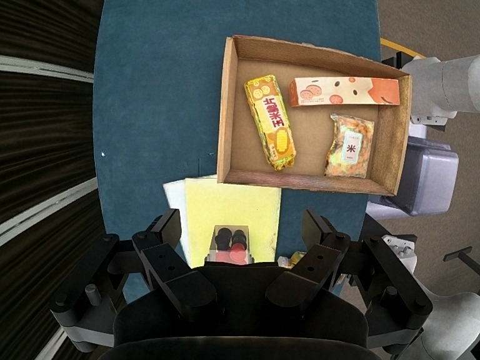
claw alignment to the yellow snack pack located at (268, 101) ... right 0.050 metres, up 0.107 metres
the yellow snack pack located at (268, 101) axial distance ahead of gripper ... 0.273 metres
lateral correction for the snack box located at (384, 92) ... right
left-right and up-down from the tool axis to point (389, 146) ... right 0.322 metres, up 0.034 metres
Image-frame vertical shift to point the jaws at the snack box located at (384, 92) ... up
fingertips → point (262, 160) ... 0.325 metres
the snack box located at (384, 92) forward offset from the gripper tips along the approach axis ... 0.237 metres
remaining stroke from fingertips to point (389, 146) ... 0.265 metres
